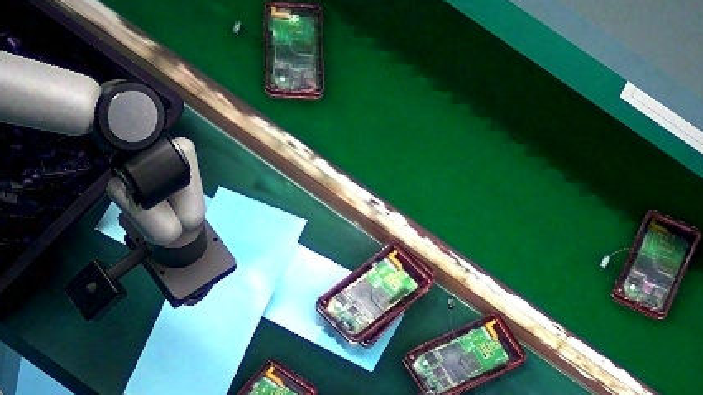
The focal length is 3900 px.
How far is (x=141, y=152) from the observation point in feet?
11.167

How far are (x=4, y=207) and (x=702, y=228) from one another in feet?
2.272

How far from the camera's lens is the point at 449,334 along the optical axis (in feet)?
12.127

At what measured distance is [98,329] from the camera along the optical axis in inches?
144.09

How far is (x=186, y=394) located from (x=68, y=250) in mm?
185

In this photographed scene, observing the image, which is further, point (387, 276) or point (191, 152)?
point (387, 276)

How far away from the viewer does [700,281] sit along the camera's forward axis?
12.476 feet

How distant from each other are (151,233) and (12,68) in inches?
8.10

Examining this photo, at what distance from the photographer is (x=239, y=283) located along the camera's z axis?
3.703 metres

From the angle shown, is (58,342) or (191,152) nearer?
(191,152)

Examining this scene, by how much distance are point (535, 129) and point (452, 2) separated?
1.725 ft

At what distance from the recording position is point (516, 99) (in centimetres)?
387.8

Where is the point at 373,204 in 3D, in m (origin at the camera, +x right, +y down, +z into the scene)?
(0.021, 0.006, 3.770)

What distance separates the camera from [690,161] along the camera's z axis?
330.4 cm

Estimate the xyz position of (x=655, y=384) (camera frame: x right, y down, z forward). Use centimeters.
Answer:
(29.2, 17.9, 373.7)

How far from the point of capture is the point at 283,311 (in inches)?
145.56

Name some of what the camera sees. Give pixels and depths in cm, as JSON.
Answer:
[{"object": "red framed circuit board", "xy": [285, 23], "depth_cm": 386.9}]
